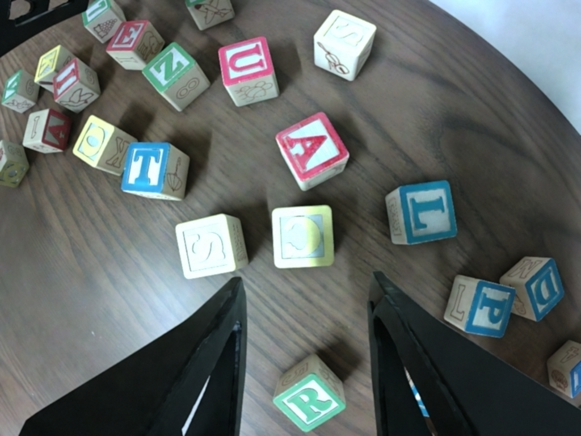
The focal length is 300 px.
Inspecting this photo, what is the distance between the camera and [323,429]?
6.51 inches

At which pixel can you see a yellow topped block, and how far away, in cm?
(307, 229), 14.6 cm

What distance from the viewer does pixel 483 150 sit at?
171mm

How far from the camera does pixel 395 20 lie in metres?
0.183

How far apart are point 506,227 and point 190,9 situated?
10.63 inches

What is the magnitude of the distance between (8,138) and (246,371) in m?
0.338

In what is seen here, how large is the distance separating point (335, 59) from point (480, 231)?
0.145 metres

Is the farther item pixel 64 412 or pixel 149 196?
pixel 149 196

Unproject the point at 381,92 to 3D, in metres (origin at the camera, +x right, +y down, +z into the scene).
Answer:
(0.061, -0.084, 0.179)

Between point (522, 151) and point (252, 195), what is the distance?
0.651ft

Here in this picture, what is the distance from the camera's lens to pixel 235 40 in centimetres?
19.1

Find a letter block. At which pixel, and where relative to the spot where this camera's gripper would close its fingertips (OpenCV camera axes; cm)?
(135, 49), offset (-11.6, -14.4, 6.9)

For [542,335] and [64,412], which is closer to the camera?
[64,412]

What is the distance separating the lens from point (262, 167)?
0.597 ft

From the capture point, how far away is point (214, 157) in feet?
0.607

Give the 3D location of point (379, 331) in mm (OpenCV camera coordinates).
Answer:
(27, 35, 83)

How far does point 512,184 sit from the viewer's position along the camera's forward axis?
0.167 m

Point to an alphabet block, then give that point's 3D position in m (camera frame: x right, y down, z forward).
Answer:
(471,302), at (0.099, 0.046, 0.137)

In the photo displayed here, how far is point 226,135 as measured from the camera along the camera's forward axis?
186 millimetres
